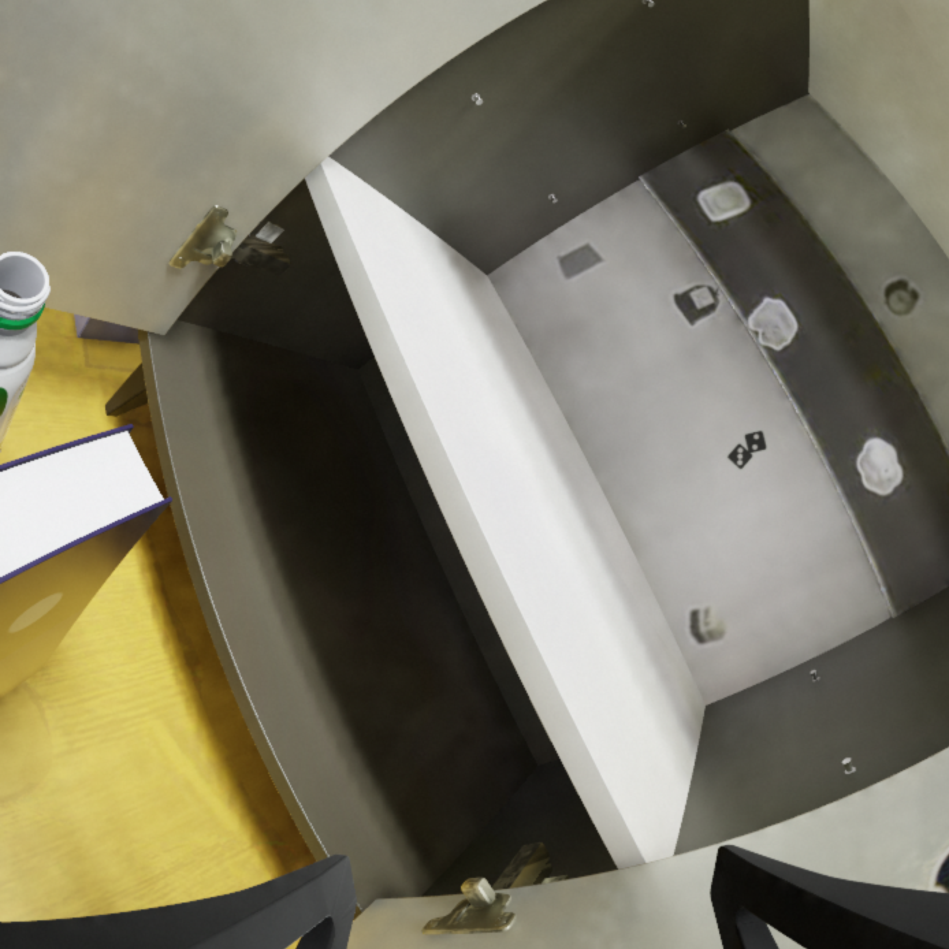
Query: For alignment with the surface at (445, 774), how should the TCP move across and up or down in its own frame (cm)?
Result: Move the gripper 7.2 cm left and 15.6 cm down.
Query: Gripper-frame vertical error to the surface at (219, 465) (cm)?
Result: In the gripper frame, the vertical correction needed to align with the surface at (219, 465) is 11.1 cm up.
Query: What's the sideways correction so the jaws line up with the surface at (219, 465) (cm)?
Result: I'd say 24.3 cm left.
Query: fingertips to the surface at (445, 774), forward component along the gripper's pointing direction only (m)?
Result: About 0.341 m, forward only.
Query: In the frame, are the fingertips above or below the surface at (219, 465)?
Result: In the frame, the fingertips are below the surface at (219, 465).
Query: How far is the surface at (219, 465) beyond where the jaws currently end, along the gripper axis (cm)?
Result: About 28.8 cm, forward only.
